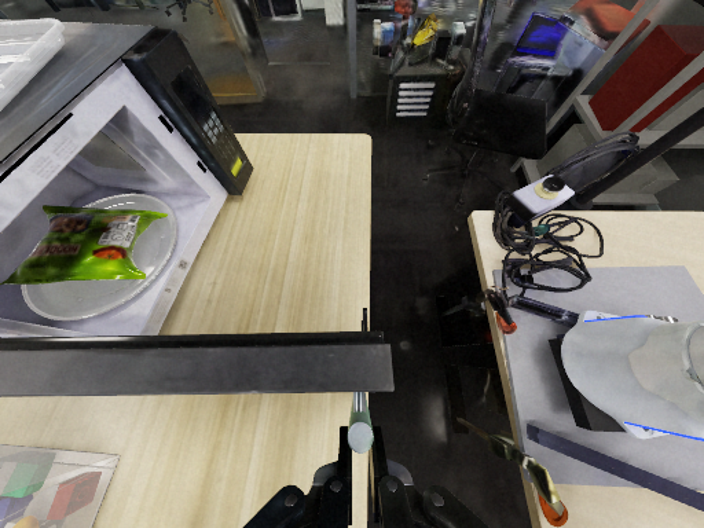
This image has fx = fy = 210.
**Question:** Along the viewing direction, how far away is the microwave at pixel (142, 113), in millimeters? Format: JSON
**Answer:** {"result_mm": 286}

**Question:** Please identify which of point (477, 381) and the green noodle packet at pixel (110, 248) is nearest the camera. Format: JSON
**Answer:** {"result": "green noodle packet at pixel (110, 248)"}

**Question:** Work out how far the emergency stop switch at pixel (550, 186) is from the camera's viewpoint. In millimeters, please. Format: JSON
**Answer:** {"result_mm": 461}

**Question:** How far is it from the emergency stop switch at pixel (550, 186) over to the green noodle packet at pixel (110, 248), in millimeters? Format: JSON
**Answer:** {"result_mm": 848}

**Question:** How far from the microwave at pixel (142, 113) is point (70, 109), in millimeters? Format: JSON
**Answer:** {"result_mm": 78}

